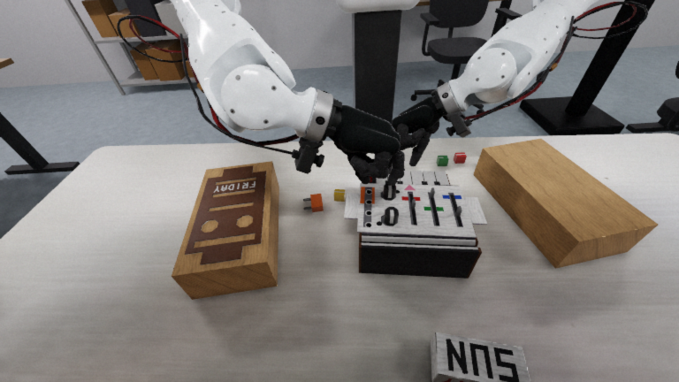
the wooden box seen at (584, 210) observed depth (inches): 19.2
line length the wooden box seen at (584, 210) to the brown panel seen at (214, 251) (inches): 25.1
less depth (the point at (425, 255) vs the point at (340, 113)): point at (340, 113)
